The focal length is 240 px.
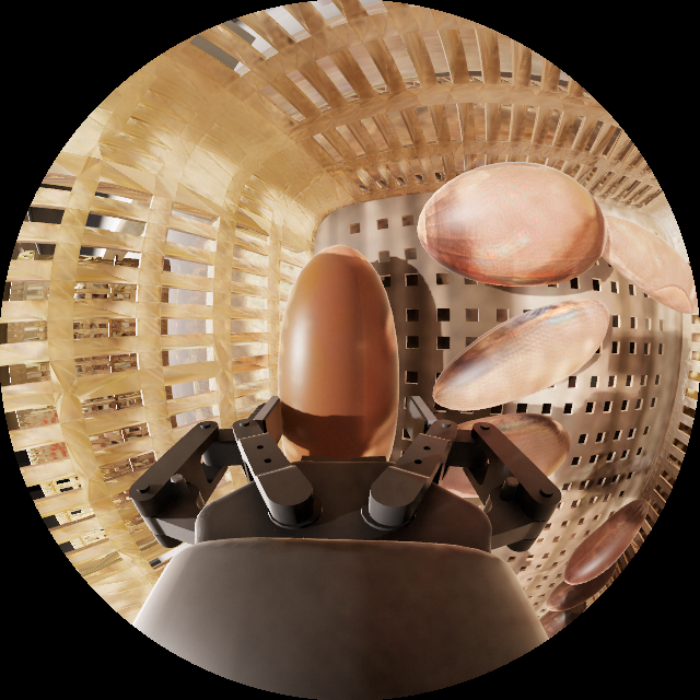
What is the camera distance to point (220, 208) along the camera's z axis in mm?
101

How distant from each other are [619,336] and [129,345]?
0.28 m

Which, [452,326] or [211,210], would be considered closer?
[211,210]

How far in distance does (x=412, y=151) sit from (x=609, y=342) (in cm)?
17.6

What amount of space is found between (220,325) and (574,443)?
23.9 cm

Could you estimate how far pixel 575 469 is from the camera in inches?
4.24

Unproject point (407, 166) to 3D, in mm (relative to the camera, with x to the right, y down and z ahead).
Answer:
(35, -111, 114)

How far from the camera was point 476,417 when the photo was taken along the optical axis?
142 millimetres

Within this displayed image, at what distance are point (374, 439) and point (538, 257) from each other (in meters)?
0.13

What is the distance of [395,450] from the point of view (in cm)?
16.8

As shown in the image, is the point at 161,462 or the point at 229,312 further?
the point at 229,312

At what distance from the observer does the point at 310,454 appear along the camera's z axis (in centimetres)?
12.6

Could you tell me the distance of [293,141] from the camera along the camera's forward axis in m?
0.09

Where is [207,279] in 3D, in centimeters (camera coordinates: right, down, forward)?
(-7.0, -3.5, 10.2)

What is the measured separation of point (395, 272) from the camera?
0.521 ft

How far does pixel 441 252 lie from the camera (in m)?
0.11

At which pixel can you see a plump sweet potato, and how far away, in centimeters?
[506,221], 7.8 centimeters

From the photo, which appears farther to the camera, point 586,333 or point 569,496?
point 569,496

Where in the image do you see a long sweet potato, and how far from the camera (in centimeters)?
(566, 325), 8.2 centimeters
